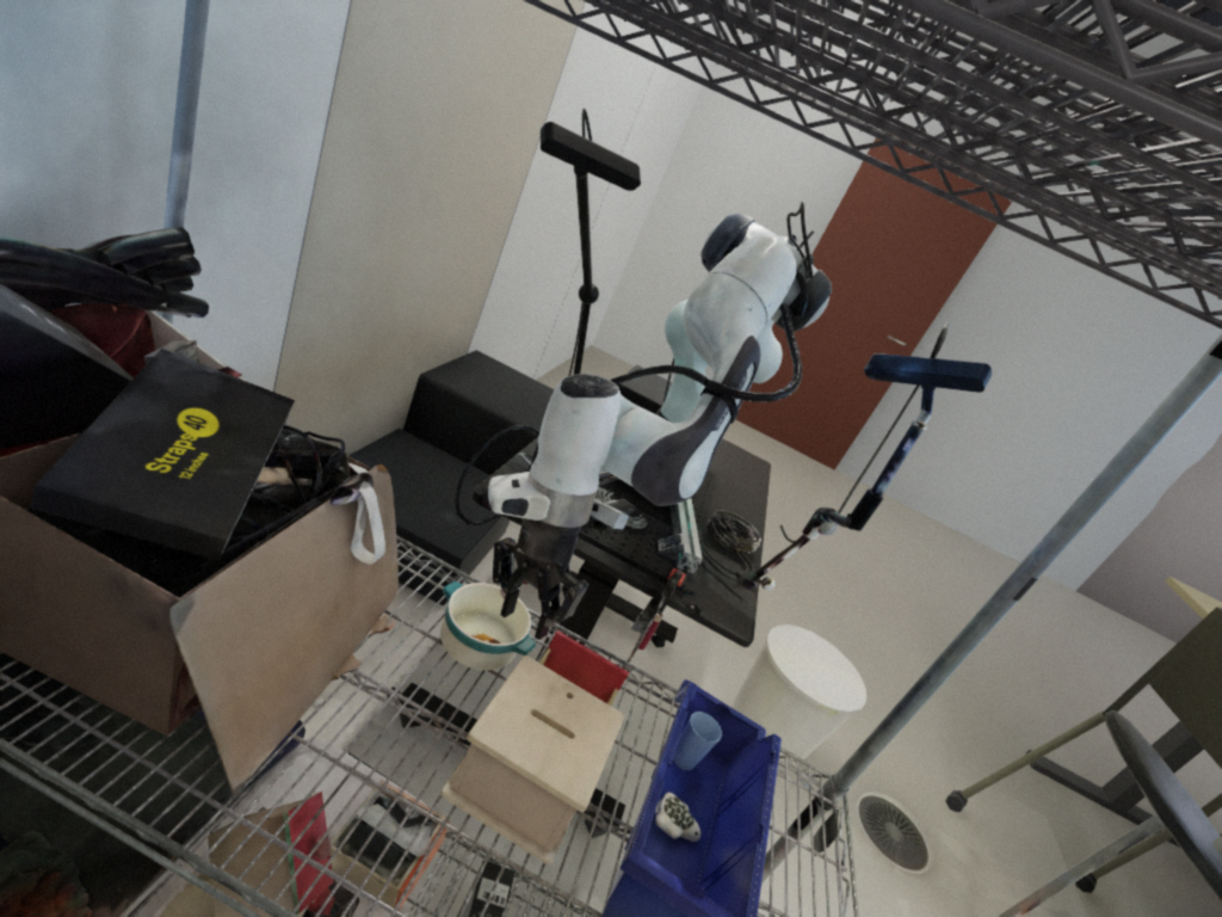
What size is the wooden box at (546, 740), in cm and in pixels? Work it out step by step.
True size ~ 25.2 cm
Edges: (490, 828), (601, 656)
Size in the image = sqrt((601 - 490)**2 + (828 - 656)**2) = 205 px
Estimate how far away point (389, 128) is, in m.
1.507
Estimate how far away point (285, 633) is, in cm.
71.1
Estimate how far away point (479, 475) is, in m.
2.332
